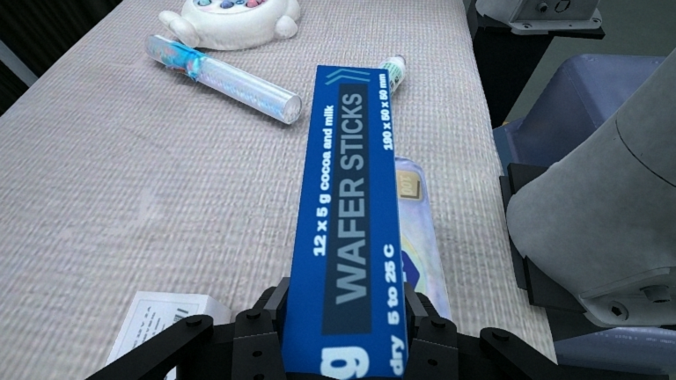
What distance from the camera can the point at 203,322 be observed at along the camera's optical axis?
0.100 m

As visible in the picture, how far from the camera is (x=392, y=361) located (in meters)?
0.109

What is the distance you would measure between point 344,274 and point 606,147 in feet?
0.750

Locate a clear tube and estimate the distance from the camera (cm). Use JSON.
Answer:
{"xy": [194, 60], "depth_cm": 44.8}

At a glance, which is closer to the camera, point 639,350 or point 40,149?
point 40,149

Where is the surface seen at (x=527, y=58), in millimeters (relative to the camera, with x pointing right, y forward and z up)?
(383, 597, 266)

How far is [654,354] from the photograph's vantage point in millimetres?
567

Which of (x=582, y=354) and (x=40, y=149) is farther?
(x=582, y=354)

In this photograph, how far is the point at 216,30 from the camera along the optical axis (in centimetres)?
50.9

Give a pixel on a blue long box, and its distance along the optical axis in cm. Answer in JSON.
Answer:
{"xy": [341, 216], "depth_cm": 14.2}

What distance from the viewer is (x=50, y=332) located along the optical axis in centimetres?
27.7

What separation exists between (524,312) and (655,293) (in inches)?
3.85

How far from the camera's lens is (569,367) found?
72.2cm

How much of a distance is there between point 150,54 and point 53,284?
0.376 meters

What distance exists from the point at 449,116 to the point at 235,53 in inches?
15.15

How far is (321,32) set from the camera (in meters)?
0.562

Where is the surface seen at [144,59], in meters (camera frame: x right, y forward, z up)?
(-0.342, 0.524, 0.232)

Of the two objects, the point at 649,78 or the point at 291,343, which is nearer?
the point at 291,343

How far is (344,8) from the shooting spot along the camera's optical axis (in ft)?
2.009
